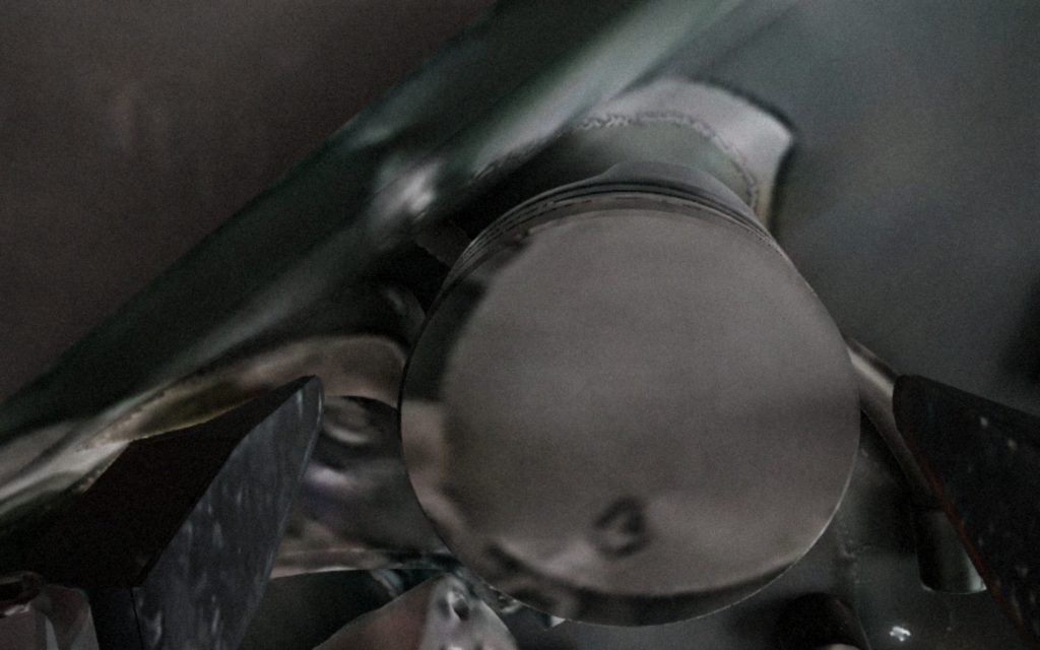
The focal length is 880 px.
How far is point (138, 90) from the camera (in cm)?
18.7
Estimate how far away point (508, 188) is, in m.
0.179
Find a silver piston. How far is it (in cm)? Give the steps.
Position in the image: (648, 392)
Opposite edges: (488, 226), (756, 592)
Size in pixels = √((756 − 488)² + (592 − 226)²) = 454 px
Physical size ≈ 6.4 cm
Distance from the camera = focal length × physical size / size in pixels = 880 × 6.4 / 454 = 12.4 cm
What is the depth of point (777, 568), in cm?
12.3
